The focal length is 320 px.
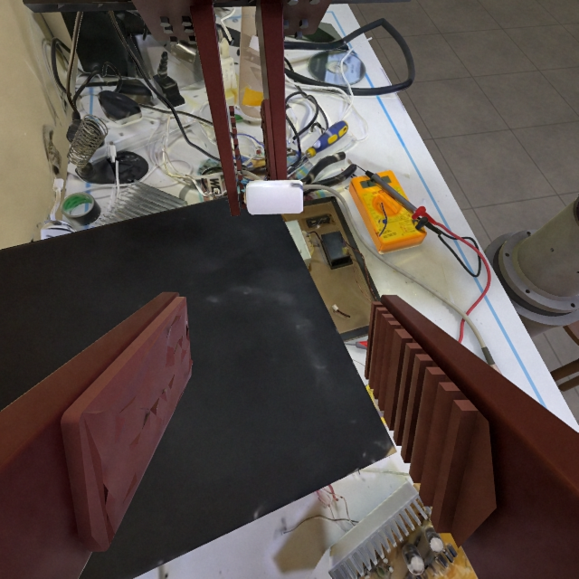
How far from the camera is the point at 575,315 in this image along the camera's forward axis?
1.531 ft

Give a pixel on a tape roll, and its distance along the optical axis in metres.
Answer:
(68,205), 0.475 metres

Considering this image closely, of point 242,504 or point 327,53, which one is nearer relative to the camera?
point 242,504

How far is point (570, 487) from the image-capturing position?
0.091 feet

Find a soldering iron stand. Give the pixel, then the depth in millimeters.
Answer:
(101, 169), 516 millimeters

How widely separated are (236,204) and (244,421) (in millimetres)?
97

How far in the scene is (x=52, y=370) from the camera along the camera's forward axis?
14.9 cm

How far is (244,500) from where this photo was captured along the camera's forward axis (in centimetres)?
13.3

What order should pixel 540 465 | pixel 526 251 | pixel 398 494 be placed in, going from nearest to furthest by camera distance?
1. pixel 540 465
2. pixel 398 494
3. pixel 526 251

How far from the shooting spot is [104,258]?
178 millimetres

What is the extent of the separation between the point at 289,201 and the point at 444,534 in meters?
0.354

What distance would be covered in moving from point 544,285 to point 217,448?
0.488m

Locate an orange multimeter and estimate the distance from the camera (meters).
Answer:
[365,194], 0.490 meters

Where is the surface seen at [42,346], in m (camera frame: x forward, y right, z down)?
(0.154, -0.117, 0.027)

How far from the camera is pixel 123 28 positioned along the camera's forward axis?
1.732 feet

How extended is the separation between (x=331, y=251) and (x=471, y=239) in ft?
0.740

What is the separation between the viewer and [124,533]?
0.124 metres

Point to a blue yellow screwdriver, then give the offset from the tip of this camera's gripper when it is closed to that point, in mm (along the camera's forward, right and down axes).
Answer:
[340, 129], offset (473, 89, -285)

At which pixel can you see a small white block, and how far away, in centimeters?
(283, 199), 11.7 centimeters

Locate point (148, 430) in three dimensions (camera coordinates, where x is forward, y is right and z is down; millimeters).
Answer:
(54, -23, 23)

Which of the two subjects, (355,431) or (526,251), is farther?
(526,251)

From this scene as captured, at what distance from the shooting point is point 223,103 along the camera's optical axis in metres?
0.127

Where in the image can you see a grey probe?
(375, 177)
